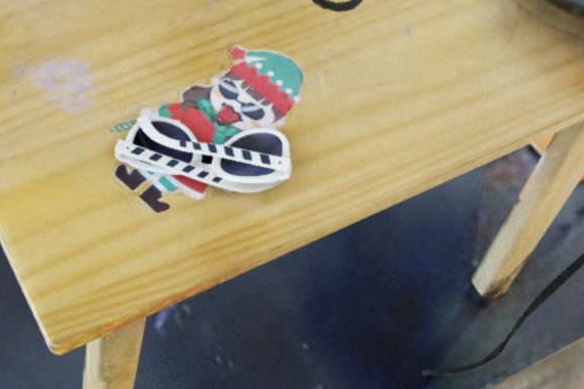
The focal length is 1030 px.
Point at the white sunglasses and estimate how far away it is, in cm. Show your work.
Location: (175, 142)
Edge pixels: (116, 145), (291, 164)
Span in pixels = √((291 - 116)² + (164 - 145)²) = 176 px
True span ≈ 12.3 cm
Depth = focal length · true span / span in pixels = 1030 · 12.3 / 176 = 72.0 cm
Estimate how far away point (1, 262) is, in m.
1.25
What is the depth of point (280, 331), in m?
1.25
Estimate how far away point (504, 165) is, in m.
1.40
